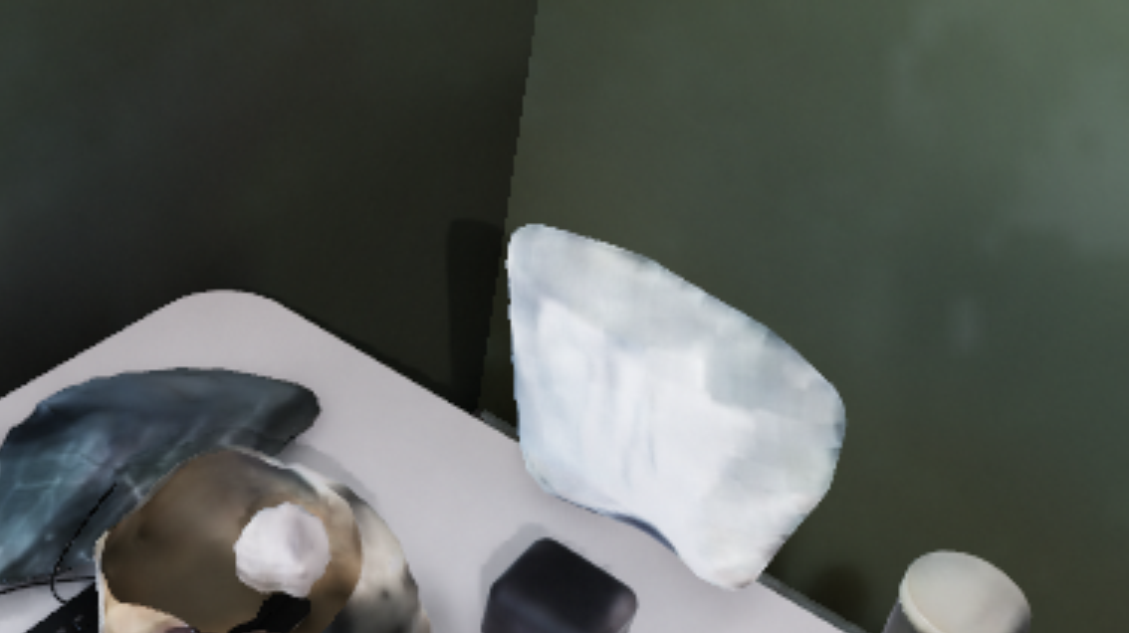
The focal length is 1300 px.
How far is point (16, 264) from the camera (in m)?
1.196
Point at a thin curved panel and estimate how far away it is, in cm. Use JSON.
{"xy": [694, 440], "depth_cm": 96.2}
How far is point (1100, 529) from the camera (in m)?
1.596
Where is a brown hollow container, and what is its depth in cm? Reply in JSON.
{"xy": [225, 529], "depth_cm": 101.8}
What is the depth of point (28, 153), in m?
1.147
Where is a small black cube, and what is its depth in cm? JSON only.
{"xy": [545, 595], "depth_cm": 97.5}
